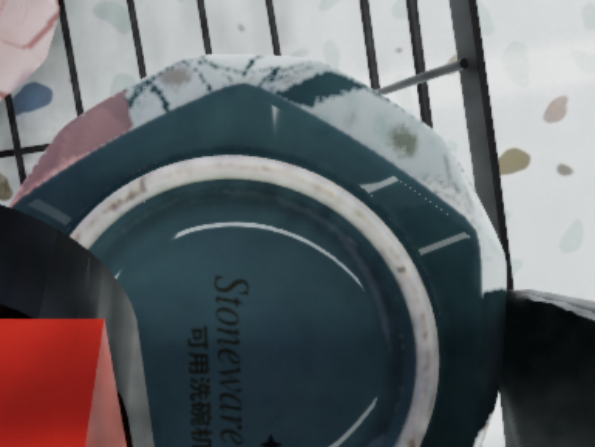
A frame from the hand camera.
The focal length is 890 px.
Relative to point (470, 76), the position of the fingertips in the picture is lower.
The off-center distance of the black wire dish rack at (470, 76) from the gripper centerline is 0.05 meters right.
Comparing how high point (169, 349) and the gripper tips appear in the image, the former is lower.
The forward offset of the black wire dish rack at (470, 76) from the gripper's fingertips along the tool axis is 0.09 meters.
